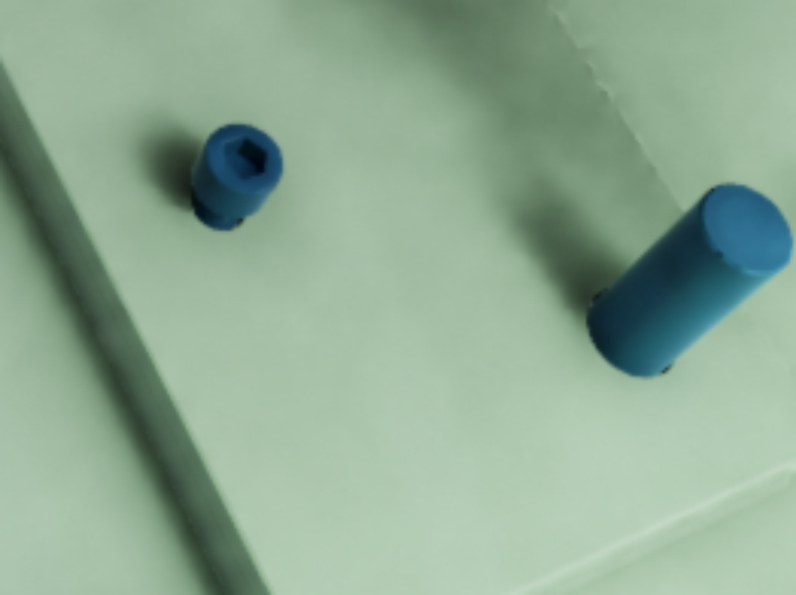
Distance, the blue cylinder at (645, 338) to the small blue bolt at (235, 177)?
a: 0.7 centimeters
b: 7.1 centimeters
c: 3.3 centimeters
d: 1.5 centimeters
b
The blue cylinder at (645, 338): how wide? I need it in centimeters.
1.6 centimeters
Width across the small blue bolt, please. I need it in centimeters.
1.2 centimeters
